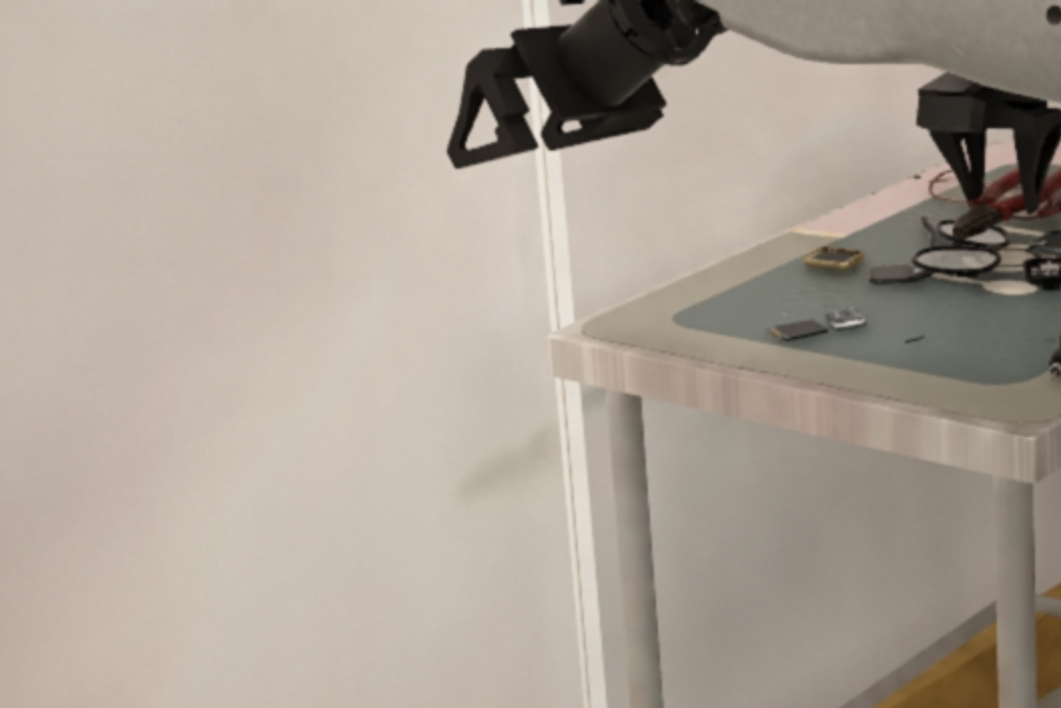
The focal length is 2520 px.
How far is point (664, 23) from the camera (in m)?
1.56
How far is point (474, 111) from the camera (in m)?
1.60
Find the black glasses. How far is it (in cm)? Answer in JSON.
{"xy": [991, 241], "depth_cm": 200.7}
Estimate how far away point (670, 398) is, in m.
1.82
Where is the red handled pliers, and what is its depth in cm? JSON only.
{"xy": [989, 207], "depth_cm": 190.3}
